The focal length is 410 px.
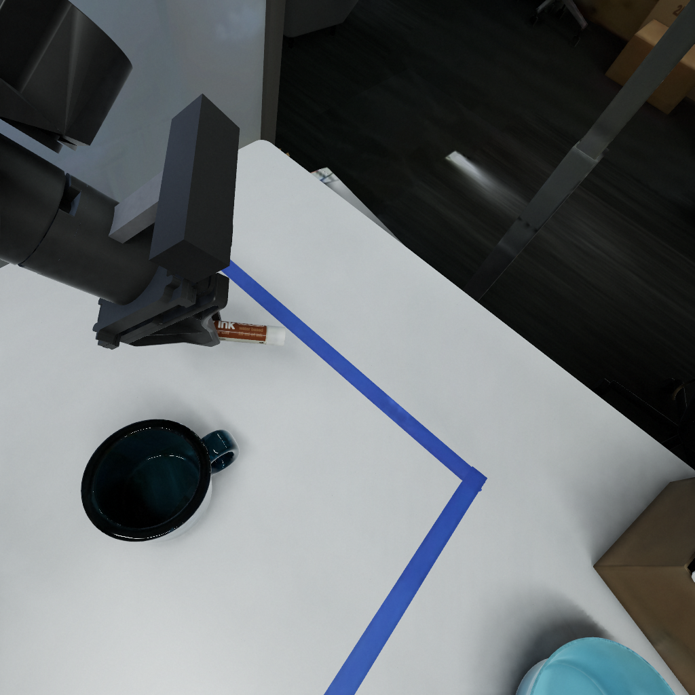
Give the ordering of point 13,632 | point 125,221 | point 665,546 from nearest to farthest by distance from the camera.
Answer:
point 125,221 < point 13,632 < point 665,546

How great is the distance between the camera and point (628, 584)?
1.532 feet

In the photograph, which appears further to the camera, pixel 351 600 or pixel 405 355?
pixel 405 355

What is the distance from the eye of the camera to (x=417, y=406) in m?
0.56

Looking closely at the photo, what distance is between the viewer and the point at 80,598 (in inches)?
15.14

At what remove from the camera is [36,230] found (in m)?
0.20

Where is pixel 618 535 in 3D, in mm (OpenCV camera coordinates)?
(348, 242, 531)

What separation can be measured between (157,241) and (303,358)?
14.62 inches

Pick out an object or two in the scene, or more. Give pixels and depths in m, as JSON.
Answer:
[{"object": "orange marker", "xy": [275, 332], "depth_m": 0.365}, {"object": "dark green mug", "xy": [165, 497], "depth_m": 0.427}]

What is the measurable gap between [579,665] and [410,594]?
0.20 metres

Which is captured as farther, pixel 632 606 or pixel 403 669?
pixel 632 606

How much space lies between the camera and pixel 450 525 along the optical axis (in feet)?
1.61

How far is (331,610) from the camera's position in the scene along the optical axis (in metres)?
0.42

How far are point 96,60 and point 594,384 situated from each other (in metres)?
1.82

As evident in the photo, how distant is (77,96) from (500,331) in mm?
594

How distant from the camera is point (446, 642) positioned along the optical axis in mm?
433

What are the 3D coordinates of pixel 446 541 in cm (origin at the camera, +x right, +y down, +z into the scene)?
(11.5, 22.6, 48.1)

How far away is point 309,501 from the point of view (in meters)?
0.47
